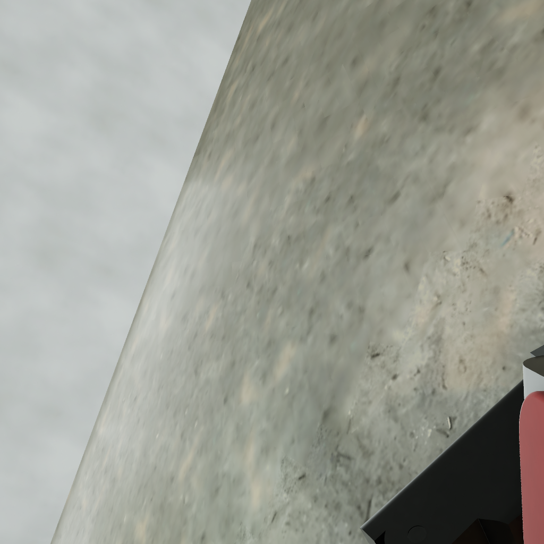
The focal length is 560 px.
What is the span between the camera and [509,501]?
0.166m

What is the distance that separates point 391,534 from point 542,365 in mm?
105

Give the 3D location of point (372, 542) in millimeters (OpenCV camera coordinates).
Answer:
(32, 88, 180)

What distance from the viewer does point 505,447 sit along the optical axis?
0.603 feet

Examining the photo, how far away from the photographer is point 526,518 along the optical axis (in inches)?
3.53

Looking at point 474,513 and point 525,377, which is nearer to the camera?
point 525,377

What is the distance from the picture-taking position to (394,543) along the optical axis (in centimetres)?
17.2

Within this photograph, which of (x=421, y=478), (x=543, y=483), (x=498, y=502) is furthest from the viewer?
(x=421, y=478)

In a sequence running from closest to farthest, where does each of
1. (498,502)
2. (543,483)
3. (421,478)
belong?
(543,483), (498,502), (421,478)

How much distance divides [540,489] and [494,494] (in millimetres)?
99

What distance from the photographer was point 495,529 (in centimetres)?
16.5

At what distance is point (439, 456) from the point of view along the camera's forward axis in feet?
0.635

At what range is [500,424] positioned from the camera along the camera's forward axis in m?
0.193

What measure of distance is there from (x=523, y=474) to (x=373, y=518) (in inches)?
4.15

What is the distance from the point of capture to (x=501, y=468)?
17.7 cm

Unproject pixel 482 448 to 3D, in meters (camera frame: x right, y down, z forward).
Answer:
(0.071, 0.059, 0.188)

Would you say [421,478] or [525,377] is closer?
[525,377]

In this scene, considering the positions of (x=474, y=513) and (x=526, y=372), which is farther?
(x=474, y=513)

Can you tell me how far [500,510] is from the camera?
0.542 ft

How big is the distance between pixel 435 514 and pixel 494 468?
0.079 ft

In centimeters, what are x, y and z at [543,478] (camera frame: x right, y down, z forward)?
(4.0, 3.0, 8.1)

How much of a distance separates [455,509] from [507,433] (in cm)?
3.4
